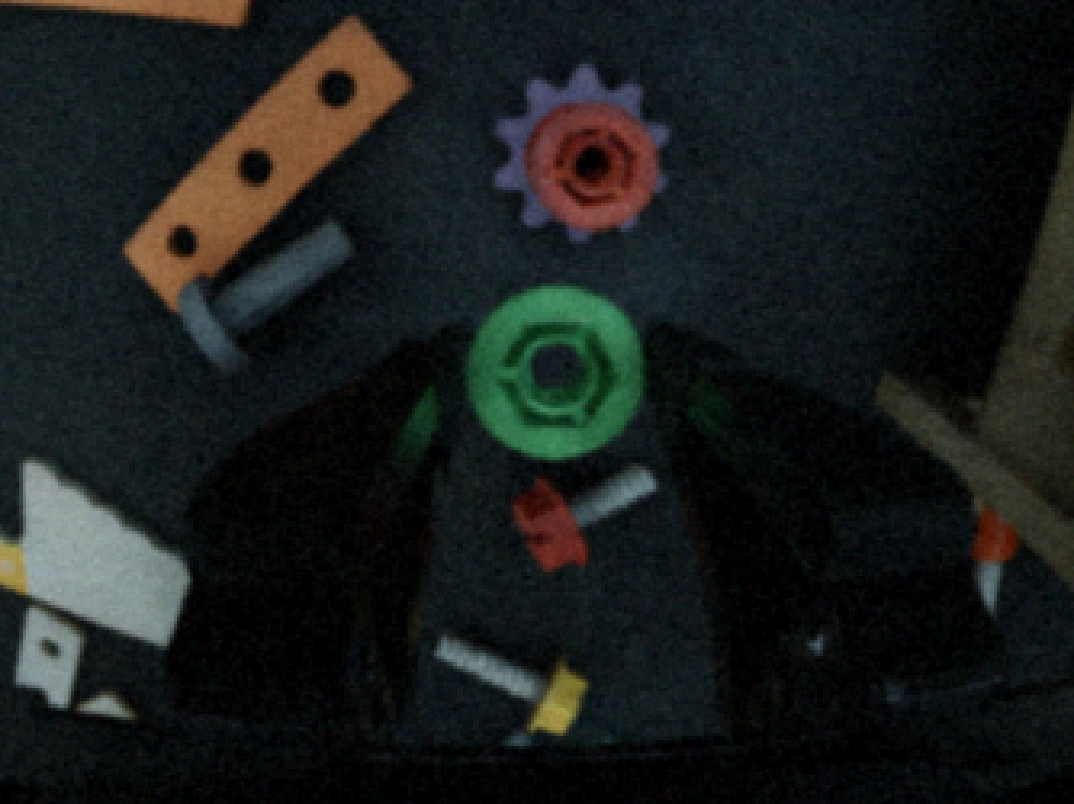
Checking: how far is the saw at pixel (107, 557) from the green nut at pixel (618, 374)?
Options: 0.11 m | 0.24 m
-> 0.24 m
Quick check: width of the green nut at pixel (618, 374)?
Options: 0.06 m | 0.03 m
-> 0.03 m
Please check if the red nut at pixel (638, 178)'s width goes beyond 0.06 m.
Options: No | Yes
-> No
